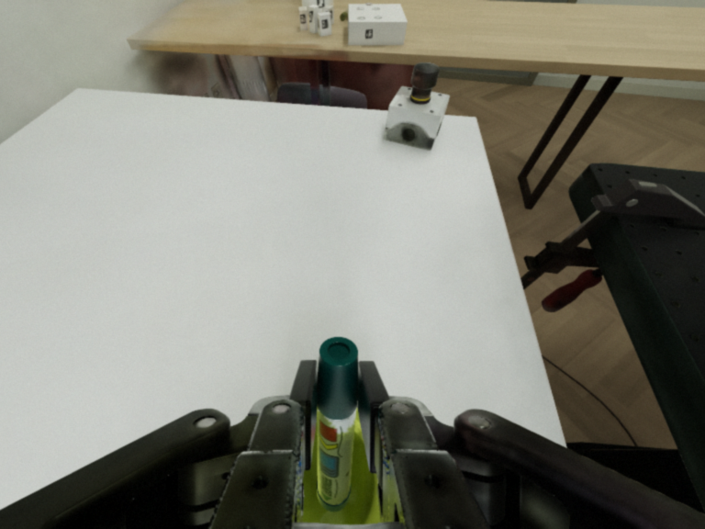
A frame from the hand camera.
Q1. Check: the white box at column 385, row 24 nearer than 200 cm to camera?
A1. Yes.

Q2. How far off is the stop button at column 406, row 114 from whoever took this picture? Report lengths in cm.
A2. 43.4 cm.

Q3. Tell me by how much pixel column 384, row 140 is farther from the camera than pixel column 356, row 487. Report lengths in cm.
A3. 26.8 cm.

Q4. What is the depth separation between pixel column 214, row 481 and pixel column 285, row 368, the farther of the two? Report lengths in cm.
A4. 19.6 cm.

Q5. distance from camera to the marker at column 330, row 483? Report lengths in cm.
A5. 13.9 cm.

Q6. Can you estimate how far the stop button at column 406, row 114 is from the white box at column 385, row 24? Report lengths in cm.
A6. 56.7 cm.

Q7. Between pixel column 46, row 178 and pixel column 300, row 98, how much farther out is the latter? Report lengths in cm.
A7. 123.3 cm.

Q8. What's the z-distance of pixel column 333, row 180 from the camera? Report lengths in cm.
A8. 41.3 cm.

